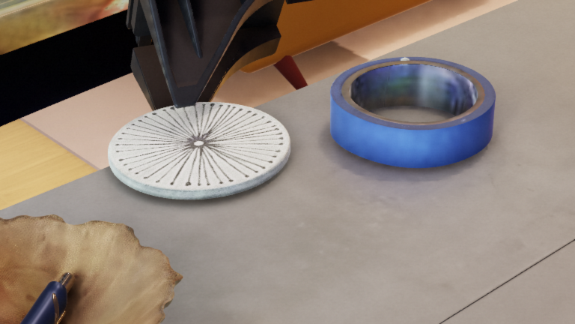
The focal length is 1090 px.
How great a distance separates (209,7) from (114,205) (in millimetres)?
151

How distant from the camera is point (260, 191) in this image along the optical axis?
1.939 feet

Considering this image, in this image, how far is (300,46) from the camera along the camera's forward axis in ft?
7.54

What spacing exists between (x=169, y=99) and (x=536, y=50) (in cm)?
25.2

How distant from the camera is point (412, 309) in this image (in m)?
0.50

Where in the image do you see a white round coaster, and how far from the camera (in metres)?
(257, 151), 0.613 metres

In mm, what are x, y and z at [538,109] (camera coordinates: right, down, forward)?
(154, -32, 666)

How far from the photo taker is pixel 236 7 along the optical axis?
0.67 meters

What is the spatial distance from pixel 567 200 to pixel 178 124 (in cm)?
22.7

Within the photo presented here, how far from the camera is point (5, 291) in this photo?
0.46m

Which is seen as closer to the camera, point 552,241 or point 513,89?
point 552,241

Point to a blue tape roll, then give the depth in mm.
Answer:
(461,96), 655 mm

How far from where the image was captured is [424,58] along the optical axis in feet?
2.21

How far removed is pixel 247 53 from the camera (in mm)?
719

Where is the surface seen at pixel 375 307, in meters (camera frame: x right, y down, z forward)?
(0.041, 0.067, 0.502)

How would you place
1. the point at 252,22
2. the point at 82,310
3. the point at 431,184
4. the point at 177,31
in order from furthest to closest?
the point at 252,22, the point at 177,31, the point at 431,184, the point at 82,310

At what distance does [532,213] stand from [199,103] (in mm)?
216

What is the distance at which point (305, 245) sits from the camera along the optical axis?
21.50 inches

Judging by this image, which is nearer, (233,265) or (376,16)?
(233,265)
